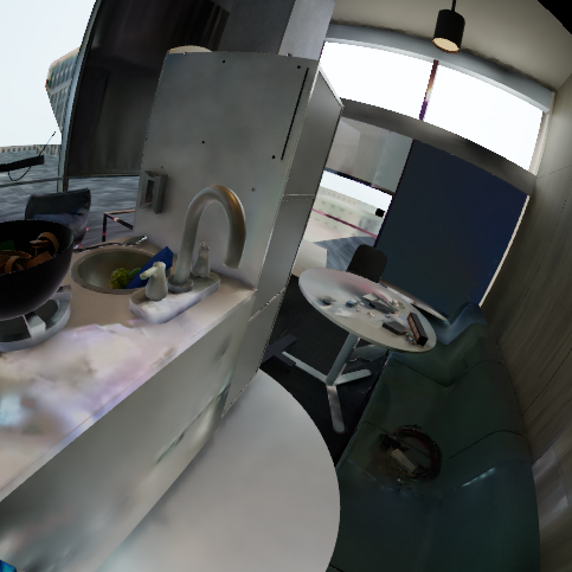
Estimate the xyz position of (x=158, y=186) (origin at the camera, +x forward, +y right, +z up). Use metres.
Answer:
(0.466, -0.218, 0.180)

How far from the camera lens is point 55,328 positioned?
241mm

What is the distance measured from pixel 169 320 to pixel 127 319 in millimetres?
53

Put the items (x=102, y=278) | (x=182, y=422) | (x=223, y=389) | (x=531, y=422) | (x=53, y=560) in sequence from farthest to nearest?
1. (x=531, y=422)
2. (x=223, y=389)
3. (x=102, y=278)
4. (x=182, y=422)
5. (x=53, y=560)

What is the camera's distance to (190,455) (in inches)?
19.83

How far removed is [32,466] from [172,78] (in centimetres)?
57.9

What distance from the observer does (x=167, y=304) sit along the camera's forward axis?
33.5 cm

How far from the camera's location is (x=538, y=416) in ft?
3.142

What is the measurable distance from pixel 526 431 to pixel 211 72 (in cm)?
175.6

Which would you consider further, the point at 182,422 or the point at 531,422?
the point at 531,422

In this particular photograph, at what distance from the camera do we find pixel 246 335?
59.0cm

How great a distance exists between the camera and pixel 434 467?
1105 millimetres

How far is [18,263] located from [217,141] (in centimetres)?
33.8

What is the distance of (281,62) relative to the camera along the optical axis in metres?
0.356

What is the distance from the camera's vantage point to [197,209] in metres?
0.329

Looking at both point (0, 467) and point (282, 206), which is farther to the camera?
point (282, 206)

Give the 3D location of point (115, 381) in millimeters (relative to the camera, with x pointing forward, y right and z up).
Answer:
(225, -154, -85)
